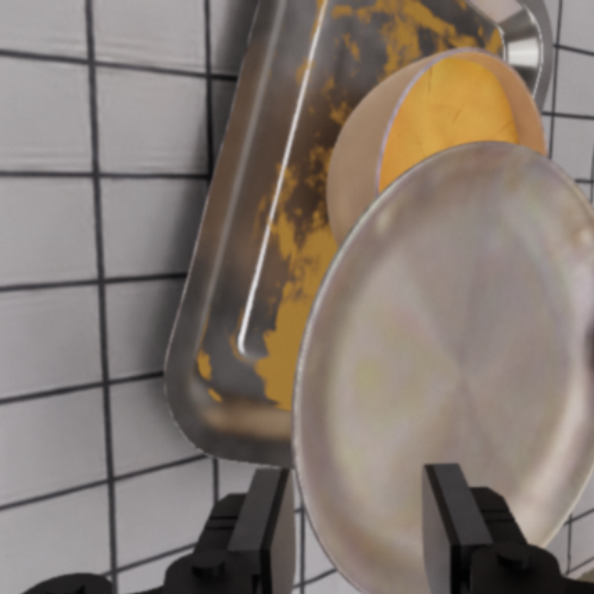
Vertically, in the tool's frame, how far is it from the tool tip's line to the surface at (228, 61)? -> Up by 4.3 inches.
need to line the fingers up with the silver plate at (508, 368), which way, left or right? -> Right.
What's the distance between the gripper's fingertips and the surface at (490, 447)? -> 4.5 inches.
how far left or right do the fingers have to go to be in line with the surface at (228, 61) -> Left by 1.9 inches.
